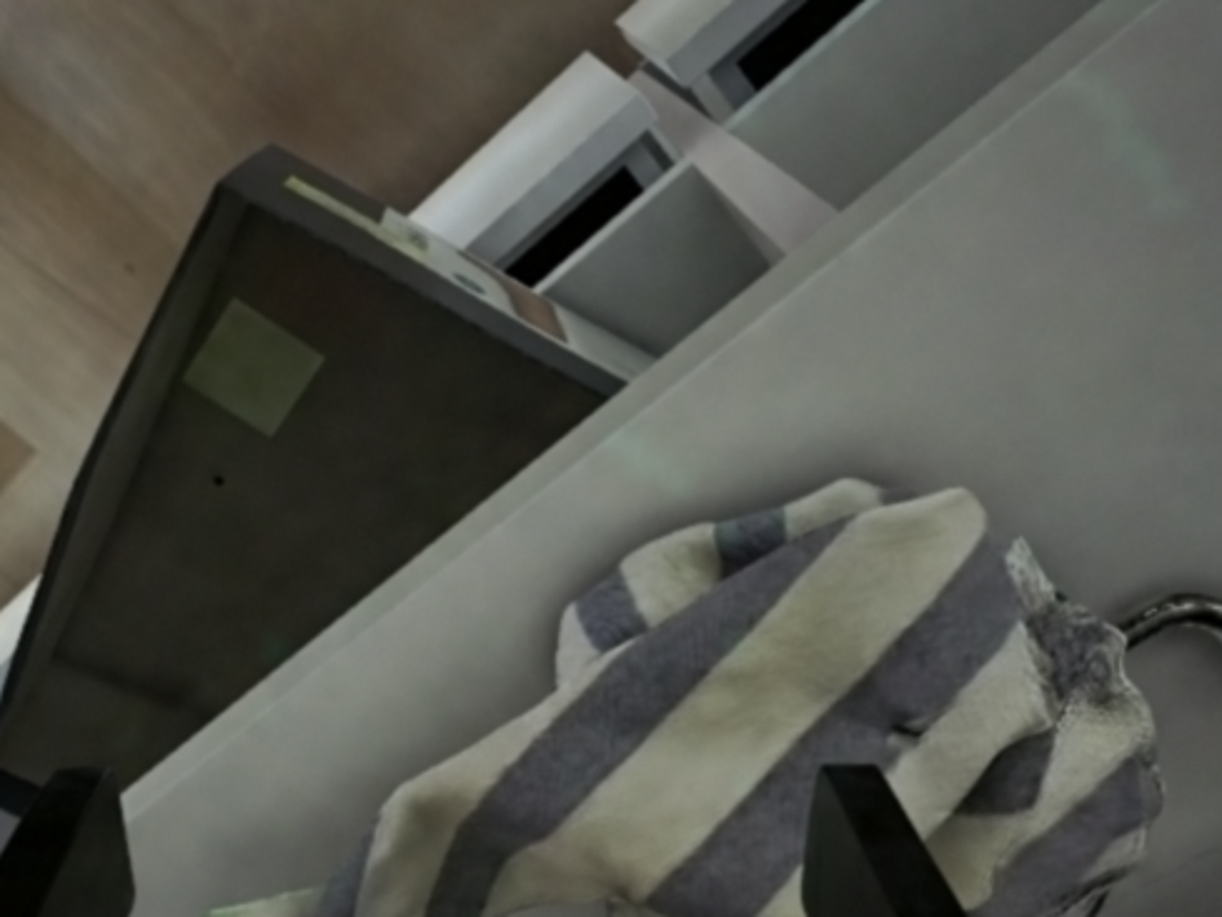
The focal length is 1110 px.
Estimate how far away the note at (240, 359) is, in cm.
50.8
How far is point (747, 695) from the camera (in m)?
0.29
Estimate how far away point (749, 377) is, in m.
0.32
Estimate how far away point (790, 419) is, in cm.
32.3
